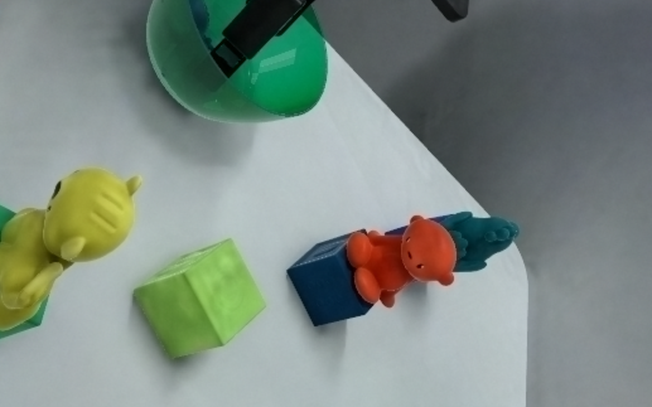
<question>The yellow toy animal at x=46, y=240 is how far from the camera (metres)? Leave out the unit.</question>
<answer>0.374</answer>
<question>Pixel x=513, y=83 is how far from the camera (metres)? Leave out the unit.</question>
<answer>1.278</answer>
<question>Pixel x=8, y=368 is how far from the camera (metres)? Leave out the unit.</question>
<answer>0.451</answer>
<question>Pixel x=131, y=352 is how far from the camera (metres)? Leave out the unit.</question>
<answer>0.522</answer>
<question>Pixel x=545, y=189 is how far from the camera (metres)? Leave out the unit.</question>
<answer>1.105</answer>
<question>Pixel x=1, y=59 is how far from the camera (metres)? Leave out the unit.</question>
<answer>0.505</answer>
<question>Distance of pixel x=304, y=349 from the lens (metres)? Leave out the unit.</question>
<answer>0.657</answer>
